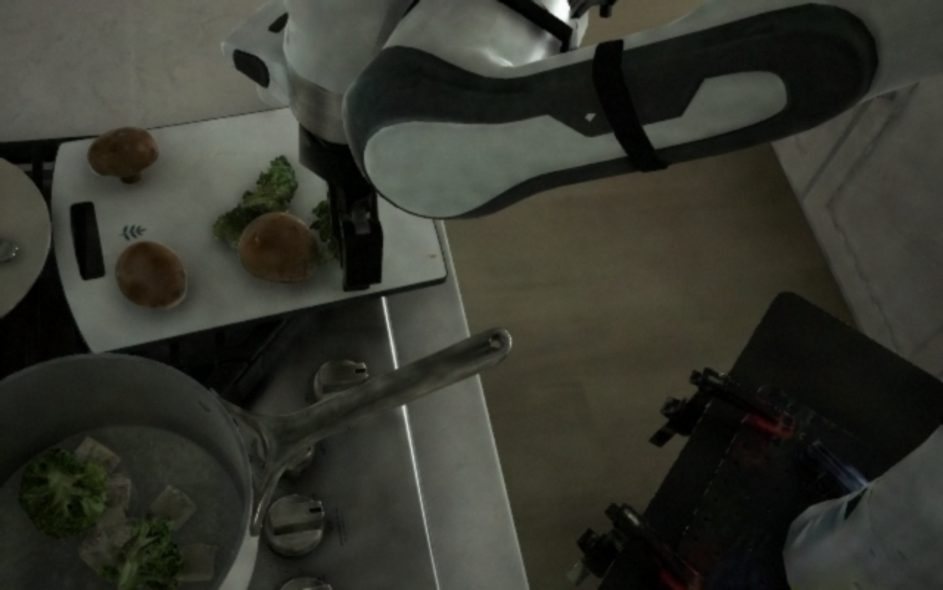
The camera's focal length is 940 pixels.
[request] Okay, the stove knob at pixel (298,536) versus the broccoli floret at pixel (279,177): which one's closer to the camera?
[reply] The stove knob.
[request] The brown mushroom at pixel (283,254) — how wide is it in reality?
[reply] 6.2cm.
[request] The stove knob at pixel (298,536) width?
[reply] 4.3cm.
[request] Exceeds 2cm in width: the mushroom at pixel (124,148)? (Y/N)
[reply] Y.
